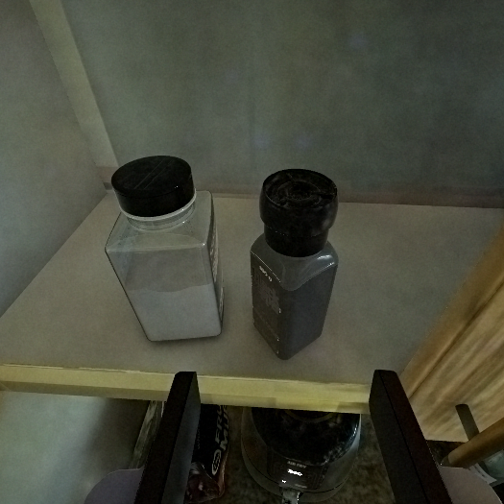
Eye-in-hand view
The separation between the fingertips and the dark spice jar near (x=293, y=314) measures 113 millimetres.
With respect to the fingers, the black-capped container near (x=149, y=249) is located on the left.
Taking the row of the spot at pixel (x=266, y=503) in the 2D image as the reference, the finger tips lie above it.
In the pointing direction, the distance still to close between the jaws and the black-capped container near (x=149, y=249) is 102 millimetres.
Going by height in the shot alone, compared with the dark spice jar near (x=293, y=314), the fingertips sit lower.
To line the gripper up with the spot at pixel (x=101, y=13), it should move 192 millimetres left and 173 millimetres up.
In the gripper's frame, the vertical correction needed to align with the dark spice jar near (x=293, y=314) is 59 millimetres down.
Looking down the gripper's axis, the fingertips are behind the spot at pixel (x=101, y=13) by 314 millimetres.
